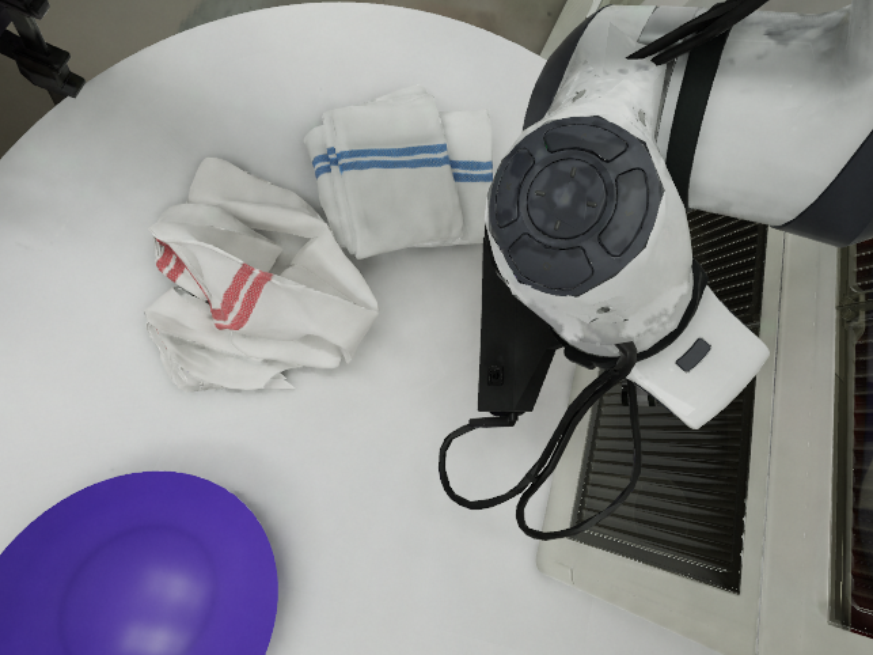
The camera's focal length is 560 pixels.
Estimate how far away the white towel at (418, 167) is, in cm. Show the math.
Physical size ≈ 20.1 cm
Endpoints: (316, 180), (492, 159)
Size in pixels = √((492 − 316)² + (180 − 159)²) = 177 px
Distance = focal length × physical size / size in pixels = 560 × 20.1 / 177 = 63.6 cm
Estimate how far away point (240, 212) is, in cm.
51.7
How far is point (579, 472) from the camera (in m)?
0.575
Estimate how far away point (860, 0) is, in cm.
18.7
